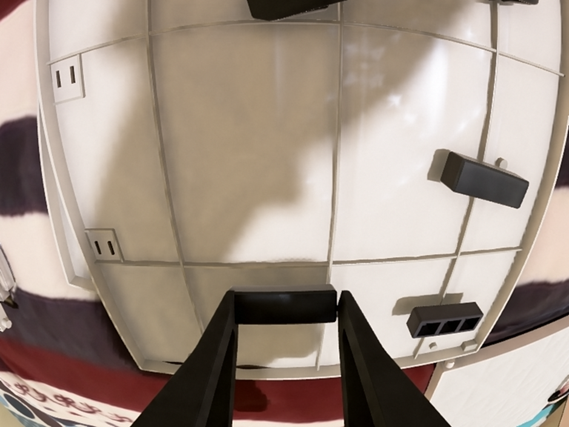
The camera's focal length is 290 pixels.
Operator: Measure how far the black rectangular block at (298, 305) and point (234, 424) are from each other. Measure in metres. Number only.
Robot: 0.184
Operator: Which has the lower depth value, the black rectangular block at (298, 305) or point (253, 382)?
Robot: black rectangular block at (298, 305)
Operator: In terms of distance to the camera, which is greater: point (307, 84) or point (70, 362)?
Robot: point (70, 362)
Operator: Please tell me the depth of point (479, 210) as seen from the camera. Measure in metres. Number only.
Robot: 0.121
Operator: Need depth of point (424, 51) from the camera. Measure in metres. Number only.
Robot: 0.090
Operator: Looking at this photo, is point (377, 62) or point (234, 424) farther from where the picture was taken?
Robot: point (234, 424)
